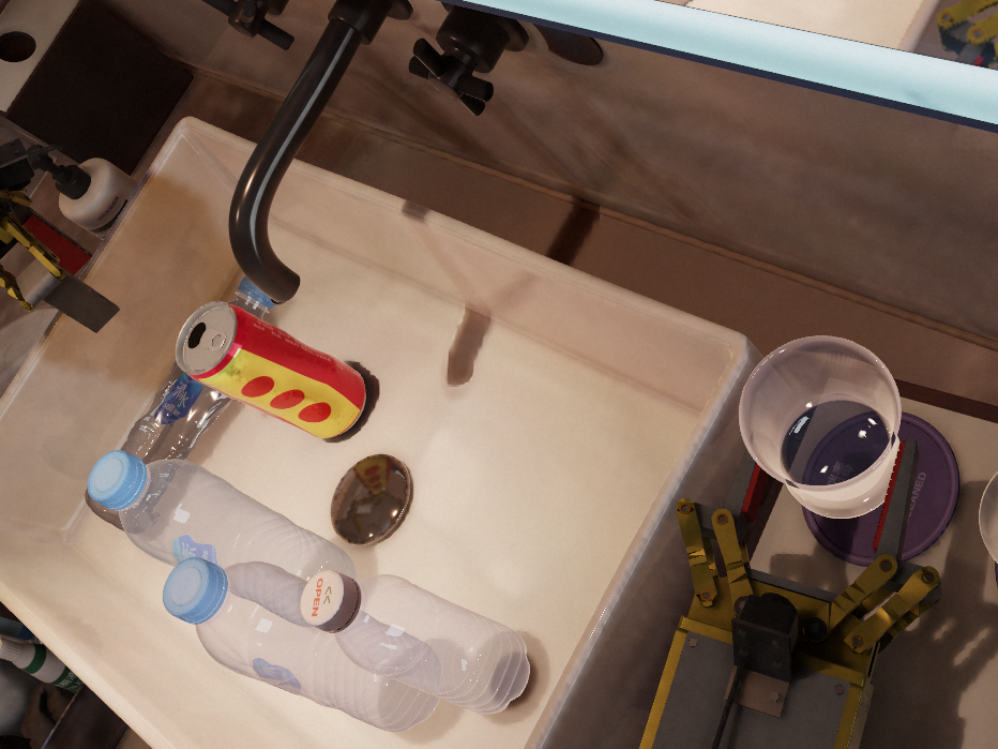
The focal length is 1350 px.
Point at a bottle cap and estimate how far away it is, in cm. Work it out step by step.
Position in the image: (323, 595)
Endpoints: (319, 628), (342, 573)
Size in the image = sqrt((342 - 319)^2 + (628 - 573)^2) = 60 px
Real size ≈ 3.1 cm
Depth = focal length * real size / size in the image = 1350 * 3.1 / 60 = 69.8 cm
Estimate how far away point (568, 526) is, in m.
0.887
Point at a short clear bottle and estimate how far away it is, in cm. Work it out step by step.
Position in the image: (431, 634)
Endpoints: (416, 687), (452, 603)
Size in the image = sqrt((452 - 416)^2 + (687 - 603)^2) = 91 px
Real size ≈ 5.2 cm
Depth = focal length * real size / size in the image = 1350 * 5.2 / 91 = 77.1 cm
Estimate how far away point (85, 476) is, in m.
1.115
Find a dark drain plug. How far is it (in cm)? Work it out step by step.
Position in the image: (369, 495)
Endpoints: (348, 543), (391, 456)
Size in the image = sqrt((391 - 348)^2 + (543 - 456)^2) = 97 px
Real size ≈ 6.8 cm
Depth = focal length * real size / size in the image = 1350 * 6.8 / 97 = 94.6 cm
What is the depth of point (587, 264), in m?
1.041
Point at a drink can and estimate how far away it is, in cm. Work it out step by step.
Position in the image: (303, 397)
Endpoints: (183, 325), (359, 417)
Size in the image = sqrt((359 - 183)^2 + (417 - 325)^2) = 199 px
Real size ≈ 14.9 cm
Depth = focal length * real size / size in the image = 1350 * 14.9 / 199 = 101.1 cm
